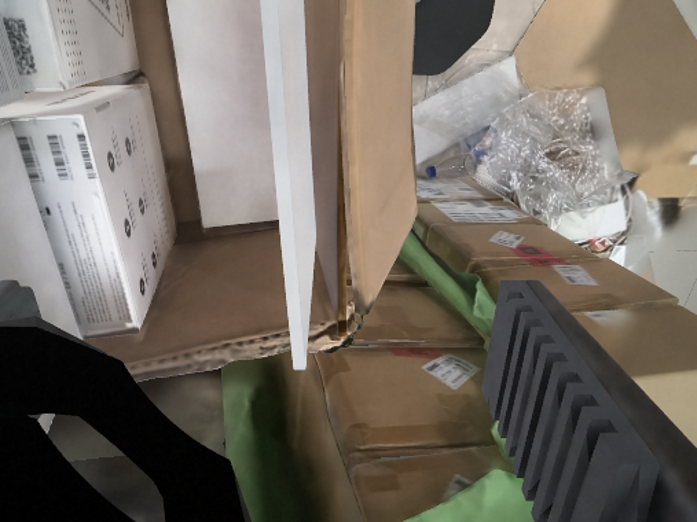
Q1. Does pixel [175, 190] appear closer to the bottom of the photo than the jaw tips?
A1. No

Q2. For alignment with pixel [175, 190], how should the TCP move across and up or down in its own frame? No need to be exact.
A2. Left 12 centimeters, down 7 centimeters

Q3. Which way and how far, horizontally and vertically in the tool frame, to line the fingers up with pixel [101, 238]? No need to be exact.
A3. Left 11 centimeters, down 5 centimeters

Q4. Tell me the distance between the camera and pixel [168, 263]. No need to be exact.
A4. Approx. 39 centimeters

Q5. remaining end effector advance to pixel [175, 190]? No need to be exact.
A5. Approx. 32 centimeters

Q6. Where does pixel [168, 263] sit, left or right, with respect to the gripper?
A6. Left

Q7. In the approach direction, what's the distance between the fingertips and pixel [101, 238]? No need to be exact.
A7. Approx. 16 centimeters

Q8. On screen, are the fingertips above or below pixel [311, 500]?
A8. Above

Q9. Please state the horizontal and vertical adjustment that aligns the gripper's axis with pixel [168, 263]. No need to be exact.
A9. Left 12 centimeters, down 12 centimeters

